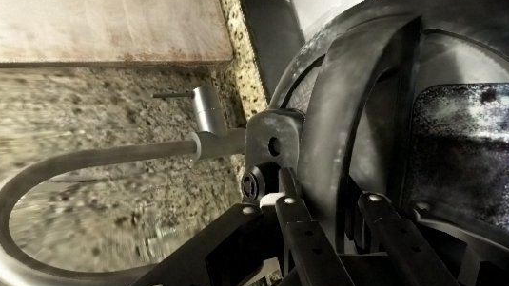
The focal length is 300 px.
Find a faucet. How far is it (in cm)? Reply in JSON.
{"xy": [212, 128], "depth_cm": 46.9}
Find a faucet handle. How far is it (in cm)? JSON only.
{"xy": [209, 102], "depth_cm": 47.6}
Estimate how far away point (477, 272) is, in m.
0.102
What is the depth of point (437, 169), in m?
0.149
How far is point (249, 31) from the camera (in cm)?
49.3
